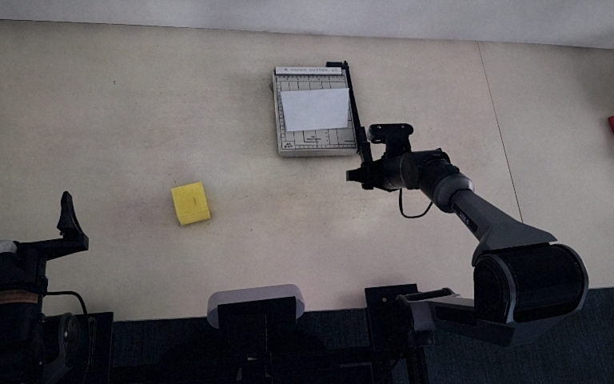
more distant of the white paper located at 316,109 / the yellow cube located at 185,204: the white paper
foreground pick, the surface at 117,312 vs the black cutter handle located at 365,154: the surface at 117,312
further back: the surface at 353,77 or the surface at 219,357: the surface at 219,357
the grey paper cutter located at 307,79 z distance from camera: 40 inches
straight-line distance the black cutter handle located at 365,154 to the grey paper cutter located at 307,79: 10 inches
